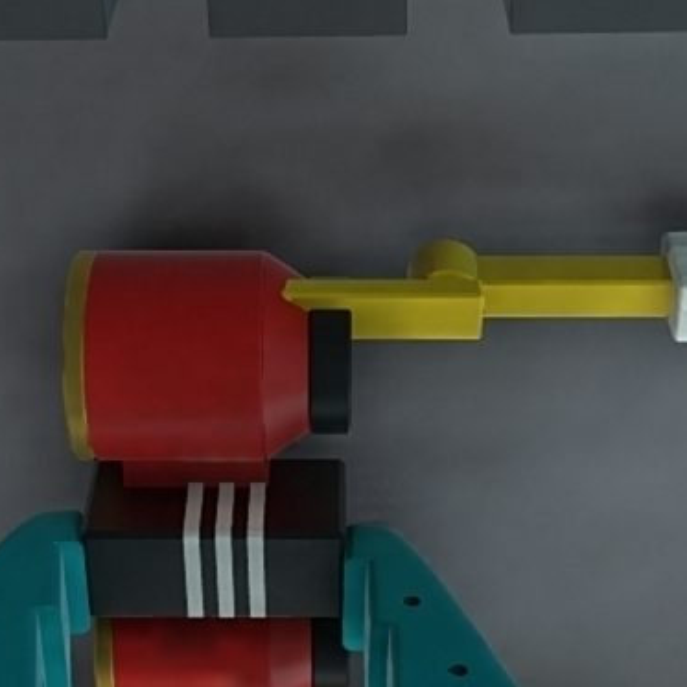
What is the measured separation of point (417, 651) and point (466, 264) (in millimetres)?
37

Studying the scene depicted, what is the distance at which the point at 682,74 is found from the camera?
15.7cm

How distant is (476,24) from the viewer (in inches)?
6.07

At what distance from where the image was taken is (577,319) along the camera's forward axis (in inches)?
6.78

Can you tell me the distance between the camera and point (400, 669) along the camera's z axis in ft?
0.464

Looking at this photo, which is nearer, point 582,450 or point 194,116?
point 194,116

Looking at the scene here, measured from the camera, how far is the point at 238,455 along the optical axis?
15.6 centimetres

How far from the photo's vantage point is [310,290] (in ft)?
0.503

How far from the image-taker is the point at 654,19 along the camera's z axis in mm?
133

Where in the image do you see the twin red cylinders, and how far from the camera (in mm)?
[221, 378], 150 mm

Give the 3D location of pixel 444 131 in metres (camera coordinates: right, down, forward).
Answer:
(0.010, -0.020, 0.160)

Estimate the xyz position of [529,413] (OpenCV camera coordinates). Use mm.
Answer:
(20, 7, 179)

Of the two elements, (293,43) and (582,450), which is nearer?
(293,43)

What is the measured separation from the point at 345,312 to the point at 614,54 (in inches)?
1.37

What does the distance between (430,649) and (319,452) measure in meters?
0.042

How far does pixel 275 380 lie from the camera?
5.93 inches

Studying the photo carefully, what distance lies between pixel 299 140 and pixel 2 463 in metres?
0.051
